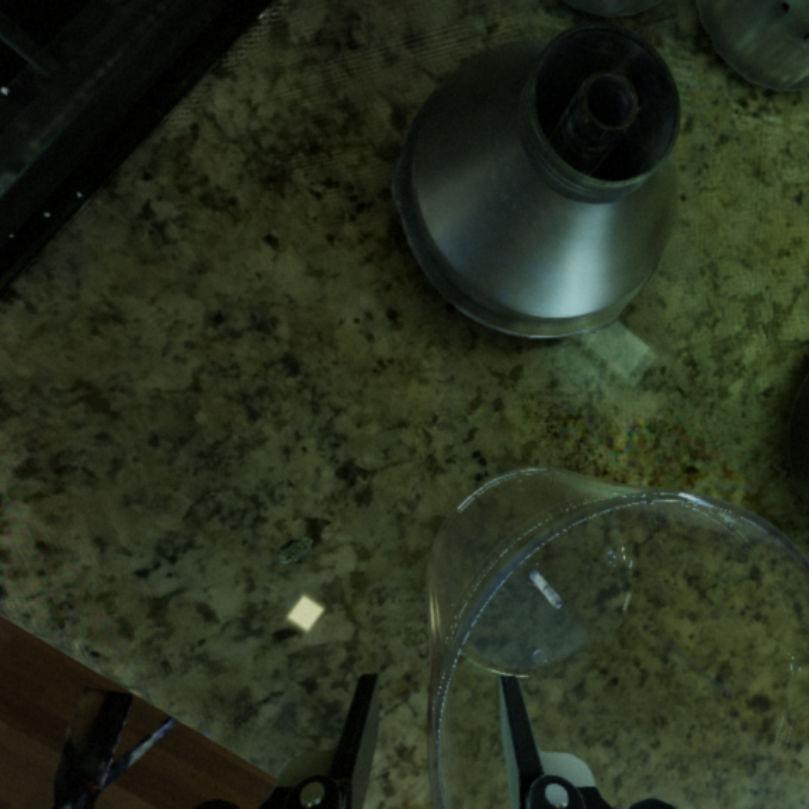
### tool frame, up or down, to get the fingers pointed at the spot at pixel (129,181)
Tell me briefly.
It's up.

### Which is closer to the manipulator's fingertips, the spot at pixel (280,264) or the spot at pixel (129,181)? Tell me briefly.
Nearer: the spot at pixel (280,264)

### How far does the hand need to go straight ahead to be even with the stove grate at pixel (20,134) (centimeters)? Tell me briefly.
About 2.5 cm.

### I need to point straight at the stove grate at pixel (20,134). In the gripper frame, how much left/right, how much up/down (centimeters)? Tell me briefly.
Shift 17.2 cm left and 21.1 cm up.

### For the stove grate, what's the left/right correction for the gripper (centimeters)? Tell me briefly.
17.2 cm left or so.

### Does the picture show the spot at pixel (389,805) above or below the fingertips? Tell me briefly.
In the picture, the spot at pixel (389,805) is below the fingertips.

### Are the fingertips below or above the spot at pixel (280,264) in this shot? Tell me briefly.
In the shot, the fingertips are below the spot at pixel (280,264).

